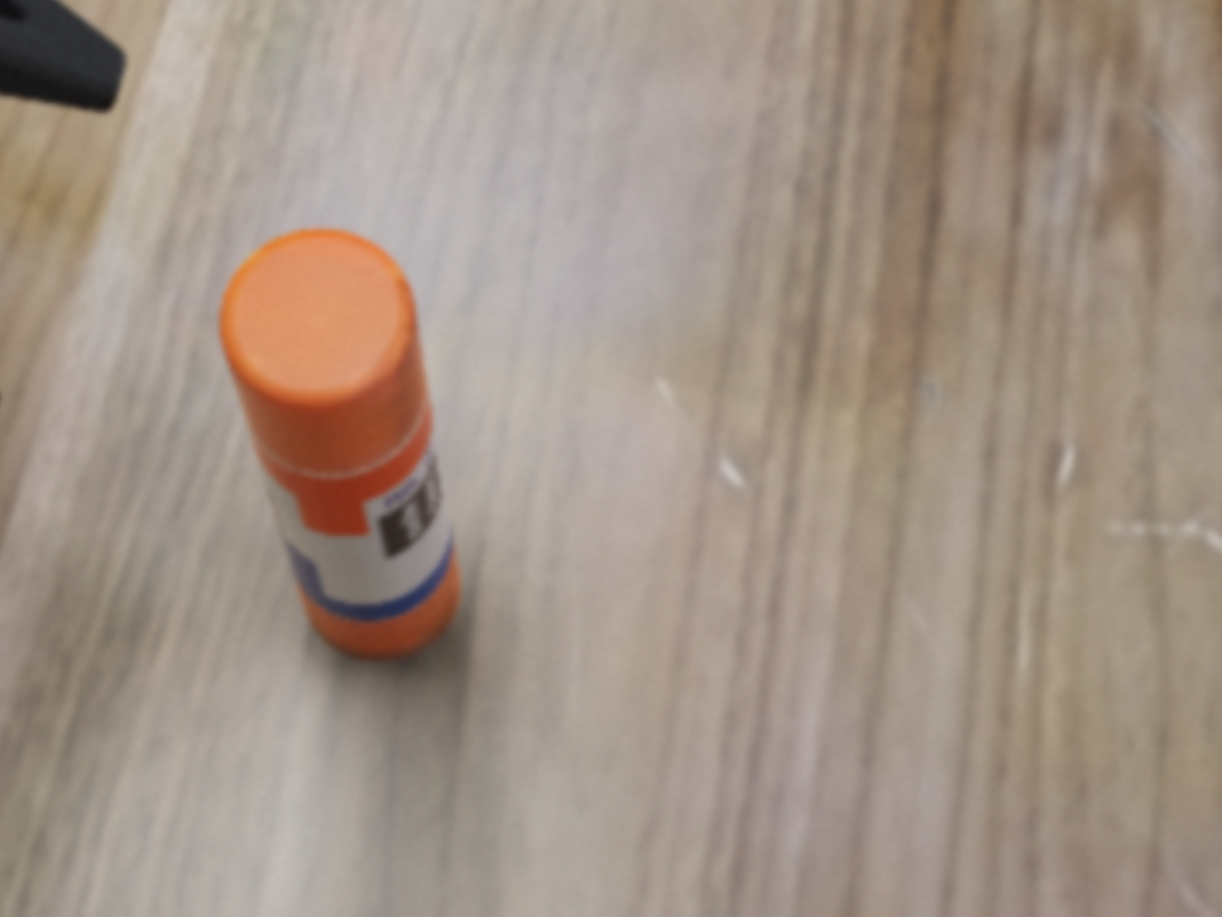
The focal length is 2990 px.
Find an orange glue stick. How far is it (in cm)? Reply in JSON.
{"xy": [334, 527], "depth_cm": 43.1}
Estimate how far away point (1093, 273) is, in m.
0.50
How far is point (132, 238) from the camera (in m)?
0.53
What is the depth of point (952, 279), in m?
0.50
